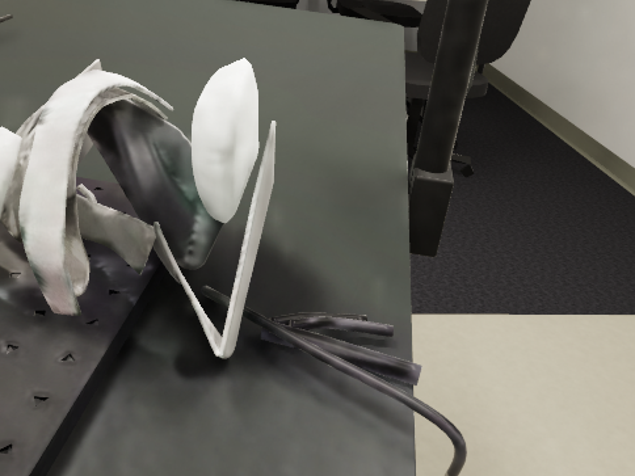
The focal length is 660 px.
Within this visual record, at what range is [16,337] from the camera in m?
0.29

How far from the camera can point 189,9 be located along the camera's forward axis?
94.8cm

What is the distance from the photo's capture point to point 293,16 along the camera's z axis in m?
0.99

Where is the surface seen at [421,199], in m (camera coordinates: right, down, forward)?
(0.080, -0.029, 0.507)

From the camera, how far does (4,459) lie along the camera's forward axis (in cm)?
23.3

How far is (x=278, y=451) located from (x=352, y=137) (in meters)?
0.36

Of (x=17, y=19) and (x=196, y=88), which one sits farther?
(x=17, y=19)

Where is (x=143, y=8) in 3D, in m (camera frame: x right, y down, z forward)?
(-0.245, -0.323, 0.921)

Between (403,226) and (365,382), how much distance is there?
0.591 feet

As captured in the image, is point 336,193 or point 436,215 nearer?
point 336,193

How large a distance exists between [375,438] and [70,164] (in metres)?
0.17

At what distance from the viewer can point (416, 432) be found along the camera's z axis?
161.7cm

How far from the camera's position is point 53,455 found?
0.813ft

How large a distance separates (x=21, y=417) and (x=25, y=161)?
13.0 cm

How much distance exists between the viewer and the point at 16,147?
28.7 centimetres

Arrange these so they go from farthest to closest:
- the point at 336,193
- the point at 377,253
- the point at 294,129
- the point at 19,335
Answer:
the point at 294,129 > the point at 336,193 > the point at 377,253 > the point at 19,335

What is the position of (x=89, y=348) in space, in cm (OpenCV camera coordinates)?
(-9.9, 4.8, 28.8)

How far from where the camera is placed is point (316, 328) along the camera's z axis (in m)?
0.33

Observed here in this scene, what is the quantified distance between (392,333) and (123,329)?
0.13 meters

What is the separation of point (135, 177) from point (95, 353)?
0.293ft

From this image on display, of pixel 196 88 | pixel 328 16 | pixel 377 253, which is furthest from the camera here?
pixel 328 16

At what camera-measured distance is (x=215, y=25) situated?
883 millimetres

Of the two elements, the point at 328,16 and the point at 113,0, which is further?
the point at 328,16
